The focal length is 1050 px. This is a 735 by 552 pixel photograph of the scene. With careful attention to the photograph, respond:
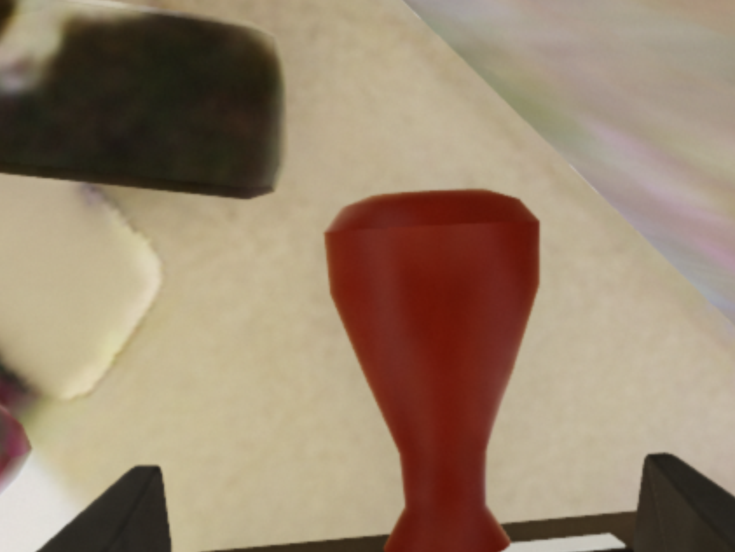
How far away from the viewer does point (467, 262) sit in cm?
14.0

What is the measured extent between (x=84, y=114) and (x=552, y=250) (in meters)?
0.078

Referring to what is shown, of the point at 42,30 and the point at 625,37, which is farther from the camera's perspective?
the point at 42,30

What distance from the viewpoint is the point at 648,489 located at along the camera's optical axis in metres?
0.113

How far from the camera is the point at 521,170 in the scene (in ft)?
0.573

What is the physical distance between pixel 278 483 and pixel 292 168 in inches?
1.96

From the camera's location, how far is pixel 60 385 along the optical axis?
163mm

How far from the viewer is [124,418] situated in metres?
0.164

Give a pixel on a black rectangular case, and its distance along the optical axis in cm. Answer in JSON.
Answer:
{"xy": [96, 98], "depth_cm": 15.1}

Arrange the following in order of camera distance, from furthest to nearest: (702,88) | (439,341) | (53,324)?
(53,324) → (439,341) → (702,88)

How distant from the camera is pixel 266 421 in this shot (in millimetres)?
167

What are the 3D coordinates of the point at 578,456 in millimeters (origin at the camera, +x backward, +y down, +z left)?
(-173, 30, -35)

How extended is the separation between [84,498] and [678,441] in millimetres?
96

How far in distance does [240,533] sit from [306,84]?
7.2 cm

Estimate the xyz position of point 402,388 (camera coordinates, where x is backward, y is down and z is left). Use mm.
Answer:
(-147, 16, -5)

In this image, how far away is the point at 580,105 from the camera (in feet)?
0.500

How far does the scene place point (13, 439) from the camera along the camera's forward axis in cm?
14.8

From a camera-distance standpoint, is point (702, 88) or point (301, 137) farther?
point (301, 137)
